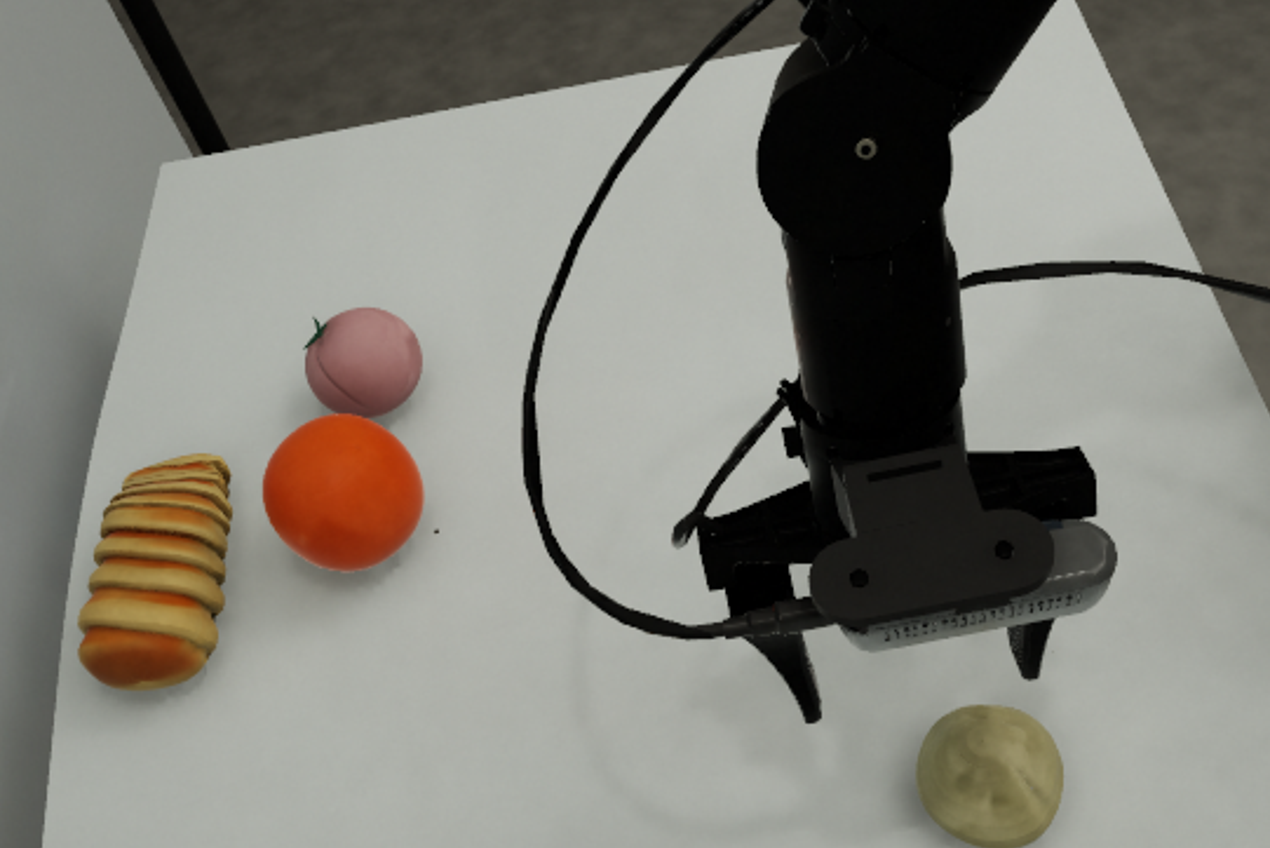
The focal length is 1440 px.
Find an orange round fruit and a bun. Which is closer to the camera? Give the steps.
Orange round fruit: at (320, 475), depth ≈ 67.8 cm
Bun: at (977, 752), depth ≈ 58.0 cm
Depths: 58.0 < 67.8
Answer: bun
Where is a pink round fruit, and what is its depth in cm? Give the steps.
Pixel: (365, 374)
Edges: (305, 362), (422, 362)
Span in pixels = 422 - 305 = 117 px
Real span ≈ 6.1 cm
Distance = focal length × real span / span in pixels = 1440 × 6.1 / 117 = 75.1 cm
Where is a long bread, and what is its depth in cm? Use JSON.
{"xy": [167, 637], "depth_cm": 67.6}
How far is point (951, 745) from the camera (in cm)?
58.8
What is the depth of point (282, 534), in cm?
69.5
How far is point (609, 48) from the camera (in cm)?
223.6
